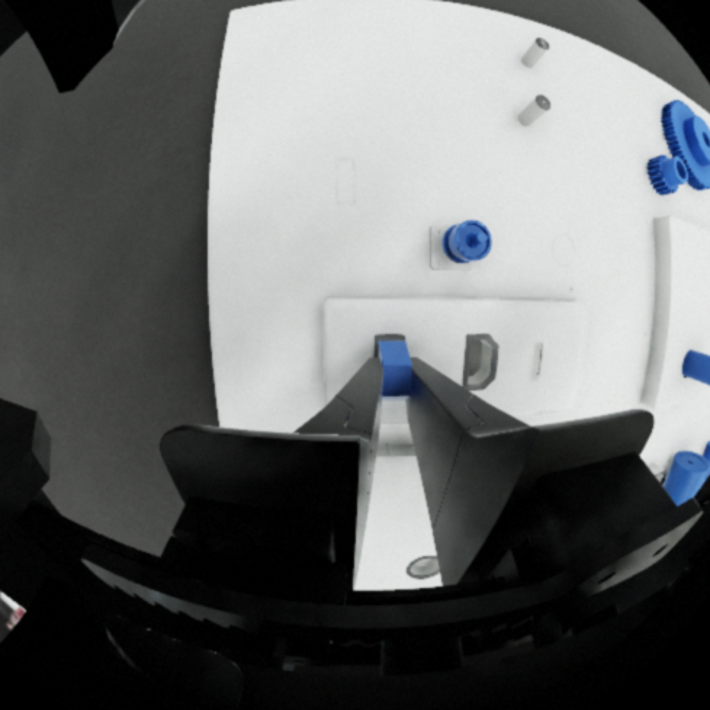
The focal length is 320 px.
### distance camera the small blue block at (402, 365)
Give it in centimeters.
The camera is 9.8 centimeters from the small blue block at (402, 365).

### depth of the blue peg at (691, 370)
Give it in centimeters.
That's 11.3 centimeters.

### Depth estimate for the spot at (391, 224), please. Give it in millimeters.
Estimated at 119 millimeters.

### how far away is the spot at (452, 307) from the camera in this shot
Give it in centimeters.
I'd say 11.8 centimeters.

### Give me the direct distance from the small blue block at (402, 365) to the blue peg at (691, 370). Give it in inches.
About 7.1 inches.

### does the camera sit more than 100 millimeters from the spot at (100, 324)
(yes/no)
yes

